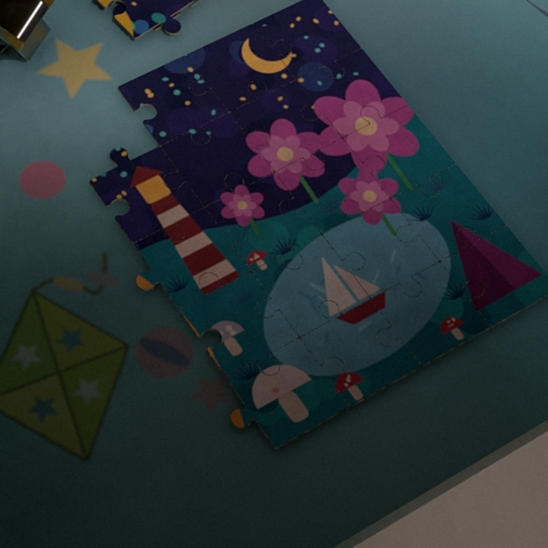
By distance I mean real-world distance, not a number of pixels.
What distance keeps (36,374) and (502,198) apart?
27.0cm

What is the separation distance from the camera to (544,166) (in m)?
0.97

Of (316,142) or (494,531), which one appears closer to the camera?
(316,142)

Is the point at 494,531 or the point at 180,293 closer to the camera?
the point at 180,293

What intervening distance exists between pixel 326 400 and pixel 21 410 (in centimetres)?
15.2

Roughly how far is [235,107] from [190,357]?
15.7cm

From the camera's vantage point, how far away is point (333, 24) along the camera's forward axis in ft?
3.29

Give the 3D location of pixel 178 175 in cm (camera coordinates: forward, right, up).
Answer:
(94.4, -5.2, 5.3)

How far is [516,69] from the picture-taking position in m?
1.00

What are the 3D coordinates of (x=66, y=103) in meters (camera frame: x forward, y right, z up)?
(0.966, -0.115, 0.094)

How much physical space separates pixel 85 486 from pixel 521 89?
341 mm

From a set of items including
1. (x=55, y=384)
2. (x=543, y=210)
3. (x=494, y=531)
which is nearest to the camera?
(x=55, y=384)

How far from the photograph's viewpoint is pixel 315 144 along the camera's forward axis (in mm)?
960

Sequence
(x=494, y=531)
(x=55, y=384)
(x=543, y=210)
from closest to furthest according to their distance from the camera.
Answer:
(x=55, y=384) < (x=543, y=210) < (x=494, y=531)

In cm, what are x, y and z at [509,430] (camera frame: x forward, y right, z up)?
(88.2, 11.9, -7.9)

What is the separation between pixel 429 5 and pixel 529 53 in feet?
0.21

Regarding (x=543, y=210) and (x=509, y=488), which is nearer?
(x=543, y=210)

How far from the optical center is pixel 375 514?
2.801 ft

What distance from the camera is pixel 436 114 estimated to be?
0.98 metres

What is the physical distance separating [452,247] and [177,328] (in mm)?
154

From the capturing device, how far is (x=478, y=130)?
97.5cm

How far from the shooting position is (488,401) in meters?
0.89

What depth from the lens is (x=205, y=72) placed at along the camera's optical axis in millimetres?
980
